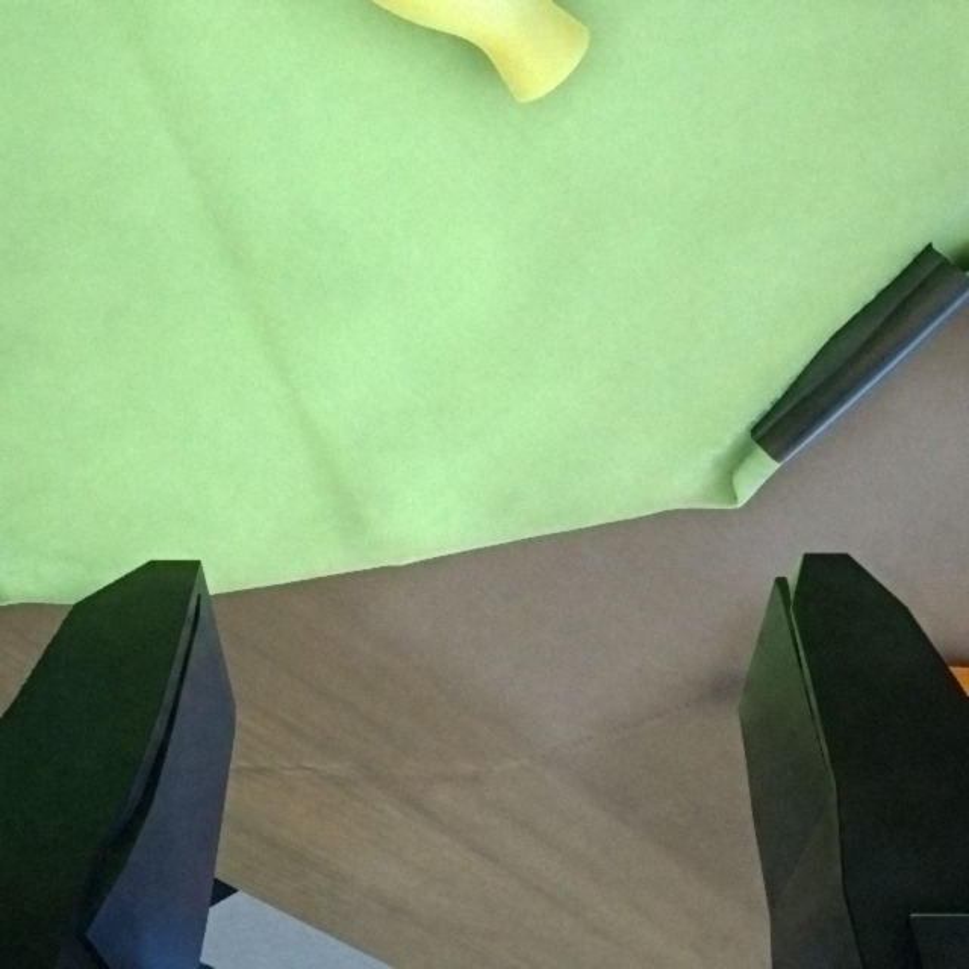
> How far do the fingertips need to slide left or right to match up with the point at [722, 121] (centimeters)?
Should be 4.1 cm to the right.
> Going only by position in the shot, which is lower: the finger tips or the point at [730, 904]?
The point at [730, 904] is lower in the shot.
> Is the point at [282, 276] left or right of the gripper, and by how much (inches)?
1.5 in to the left, roughly.
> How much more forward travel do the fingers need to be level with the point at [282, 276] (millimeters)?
Close to 96 mm.
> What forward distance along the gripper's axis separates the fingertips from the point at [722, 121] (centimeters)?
About 10.5 cm along the axis.
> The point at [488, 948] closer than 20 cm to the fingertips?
Nope
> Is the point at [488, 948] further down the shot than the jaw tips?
Yep.
